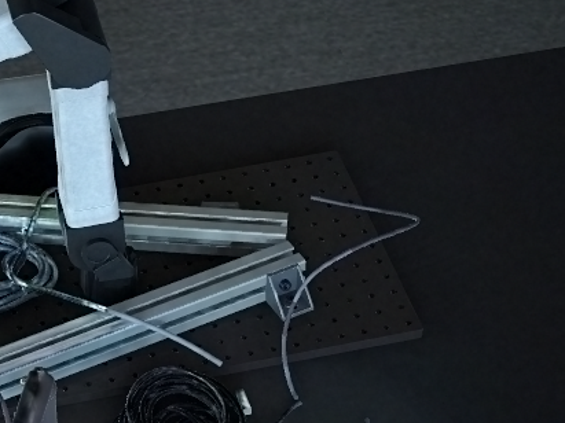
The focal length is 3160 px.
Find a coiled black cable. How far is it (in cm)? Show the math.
Location: (189, 383)
Edge pixels: (125, 406), (240, 406)
Apparent size = 240 − 125 = 115 px
Real size ≈ 11.9 cm
Depth = focal length × real size / apparent size = 3160 × 11.9 / 115 = 327.0 cm
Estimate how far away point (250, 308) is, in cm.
341.0
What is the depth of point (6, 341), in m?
3.366
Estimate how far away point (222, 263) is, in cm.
346.4
